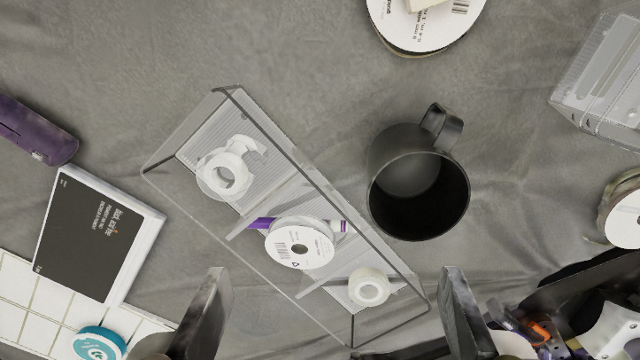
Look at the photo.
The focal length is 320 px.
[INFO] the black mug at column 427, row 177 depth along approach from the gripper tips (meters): 0.180
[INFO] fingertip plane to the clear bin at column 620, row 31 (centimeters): 16.1
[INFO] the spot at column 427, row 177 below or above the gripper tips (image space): above
